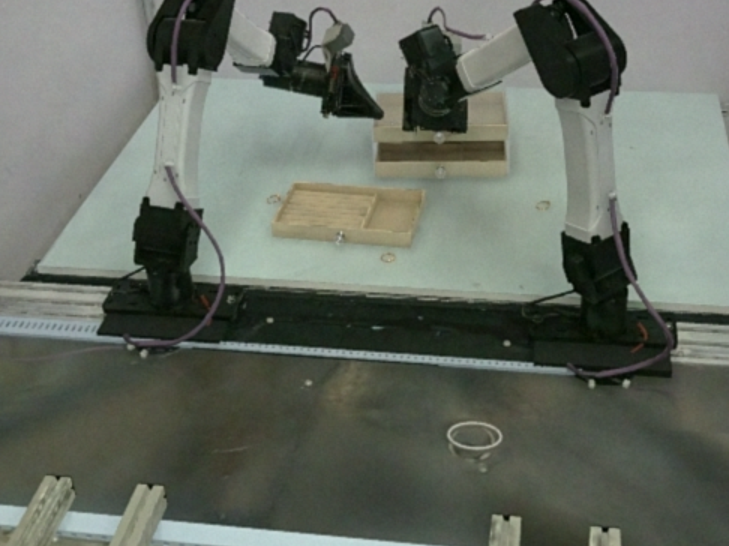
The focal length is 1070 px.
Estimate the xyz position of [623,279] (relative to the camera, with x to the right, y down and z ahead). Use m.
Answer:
(0.344, 0.009, 1.412)

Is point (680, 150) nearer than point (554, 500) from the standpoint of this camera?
No

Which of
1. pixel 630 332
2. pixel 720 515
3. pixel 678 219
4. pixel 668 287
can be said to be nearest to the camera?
pixel 720 515

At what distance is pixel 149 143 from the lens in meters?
2.003

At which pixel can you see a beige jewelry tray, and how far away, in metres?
(351, 219), 1.716 metres

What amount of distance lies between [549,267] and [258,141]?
0.654m

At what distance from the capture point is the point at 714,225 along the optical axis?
1.676m

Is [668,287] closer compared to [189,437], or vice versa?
[189,437]

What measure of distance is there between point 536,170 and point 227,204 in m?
0.536

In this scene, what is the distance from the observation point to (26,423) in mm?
1383

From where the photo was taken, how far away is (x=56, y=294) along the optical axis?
1.615m

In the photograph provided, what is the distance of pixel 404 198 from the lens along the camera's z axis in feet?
5.802

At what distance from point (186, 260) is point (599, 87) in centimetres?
60.6

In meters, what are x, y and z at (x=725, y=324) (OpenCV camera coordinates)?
(0.510, 0.073, 1.501)

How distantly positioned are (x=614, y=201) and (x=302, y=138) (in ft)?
2.601

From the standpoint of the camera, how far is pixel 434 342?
1.471 m

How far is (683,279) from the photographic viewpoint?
1563 mm

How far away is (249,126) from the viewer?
6.690ft
